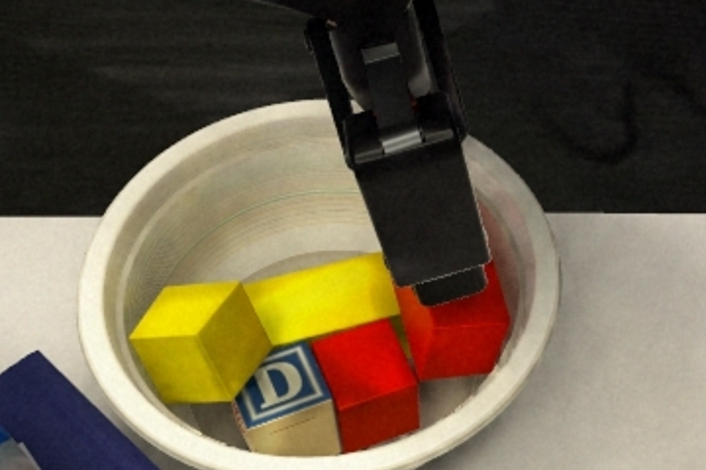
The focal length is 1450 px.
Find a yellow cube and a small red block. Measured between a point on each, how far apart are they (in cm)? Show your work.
Yellow cube: pixel (179, 351), depth ≈ 46.2 cm
Small red block: pixel (383, 408), depth ≈ 48.5 cm
Offset across the image ≈ 6.6 cm
Depth offset = 48.5 - 46.2 = 2.3 cm
Straight-line distance = √(offset across the image² + depth offset²) = √(6.6² + 2.3²) = 7.0 cm
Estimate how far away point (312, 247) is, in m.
0.548
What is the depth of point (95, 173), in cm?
160.3
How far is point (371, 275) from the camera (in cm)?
51.2
